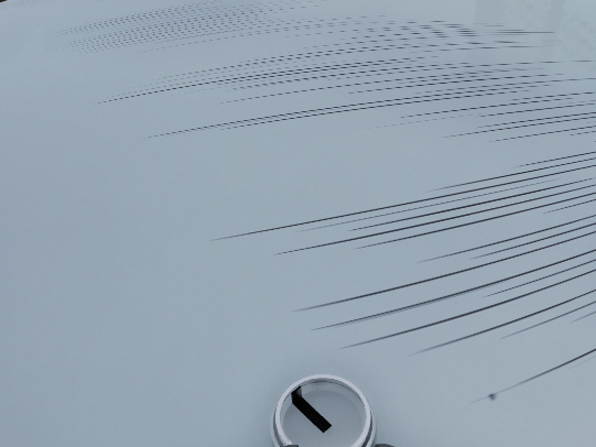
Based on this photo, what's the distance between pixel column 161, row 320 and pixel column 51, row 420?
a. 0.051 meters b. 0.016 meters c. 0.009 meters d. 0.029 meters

a.

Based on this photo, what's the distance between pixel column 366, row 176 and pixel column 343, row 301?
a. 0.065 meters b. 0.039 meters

a.

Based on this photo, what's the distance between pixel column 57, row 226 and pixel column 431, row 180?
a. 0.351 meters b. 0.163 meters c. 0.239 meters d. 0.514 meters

b.

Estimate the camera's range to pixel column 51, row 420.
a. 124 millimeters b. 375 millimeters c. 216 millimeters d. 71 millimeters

a.

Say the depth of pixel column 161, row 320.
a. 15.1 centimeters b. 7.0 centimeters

a.

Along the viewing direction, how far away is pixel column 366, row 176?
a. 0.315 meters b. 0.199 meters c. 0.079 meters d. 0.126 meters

b.

